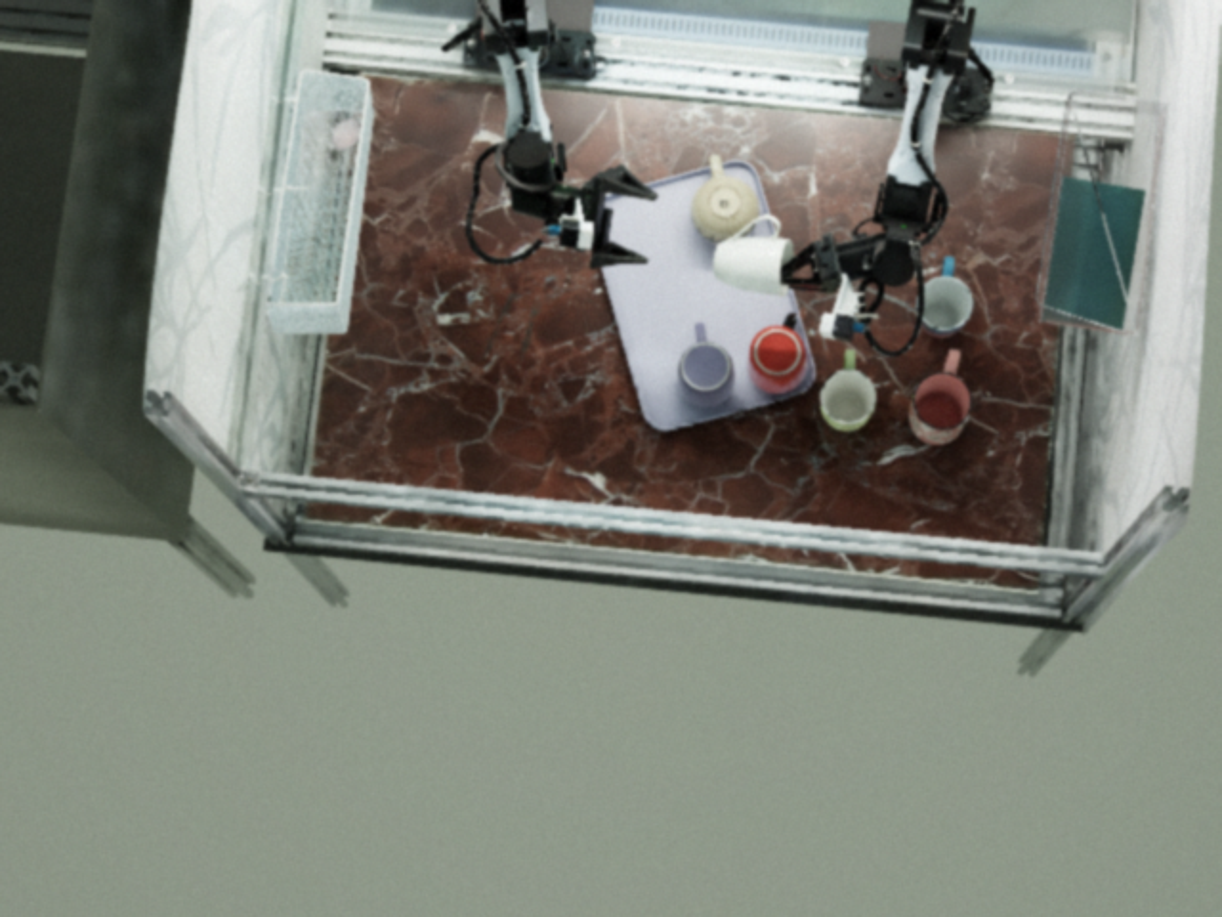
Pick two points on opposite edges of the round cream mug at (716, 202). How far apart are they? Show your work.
Real size ≈ 10.0 cm
Edge pixels: (693, 227), (740, 179)
Size in pixels = sqrt((740 - 693)^2 + (227 - 179)^2) = 67 px
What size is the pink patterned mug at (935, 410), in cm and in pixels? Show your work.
Real size ≈ 11.1 cm
Edge pixels: (914, 434), (964, 381)
Size in pixels = sqrt((964 - 914)^2 + (434 - 381)^2) = 73 px
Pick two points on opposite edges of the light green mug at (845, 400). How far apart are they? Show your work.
Real size ≈ 9.0 cm
Edge pixels: (830, 423), (864, 374)
Size in pixels = sqrt((864 - 830)^2 + (423 - 374)^2) = 60 px
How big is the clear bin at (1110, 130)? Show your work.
Real size ≈ 33.9 cm
Edge pixels: (1086, 328), (1115, 95)
Size in pixels = sqrt((1115 - 1086)^2 + (328 - 95)^2) = 235 px
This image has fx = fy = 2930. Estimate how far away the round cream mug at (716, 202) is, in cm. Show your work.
Distance = focal length * real size / size in pixels = 2930 * 10.0 / 67 = 437.3 cm
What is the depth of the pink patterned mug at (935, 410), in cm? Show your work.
Distance = focal length * real size / size in pixels = 2930 * 11.1 / 73 = 445.5 cm
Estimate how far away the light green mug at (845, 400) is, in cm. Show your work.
Distance = focal length * real size / size in pixels = 2930 * 9.0 / 60 = 439.5 cm
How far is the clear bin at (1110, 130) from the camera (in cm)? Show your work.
Distance = focal length * real size / size in pixels = 2930 * 33.9 / 235 = 422.7 cm
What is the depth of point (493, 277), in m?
4.455
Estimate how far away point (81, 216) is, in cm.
362.8
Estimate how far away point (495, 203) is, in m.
4.477
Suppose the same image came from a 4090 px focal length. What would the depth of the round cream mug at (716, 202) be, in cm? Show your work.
Distance = focal length * real size / size in pixels = 4090 * 10.0 / 67 = 610.4 cm
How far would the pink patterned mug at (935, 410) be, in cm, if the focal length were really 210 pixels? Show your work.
Distance = focal length * real size / size in pixels = 210 * 11.1 / 73 = 31.9 cm
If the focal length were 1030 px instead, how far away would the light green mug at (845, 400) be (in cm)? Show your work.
Distance = focal length * real size / size in pixels = 1030 * 9.0 / 60 = 154.5 cm
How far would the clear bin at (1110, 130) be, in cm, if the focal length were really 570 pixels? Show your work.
Distance = focal length * real size / size in pixels = 570 * 33.9 / 235 = 82.2 cm
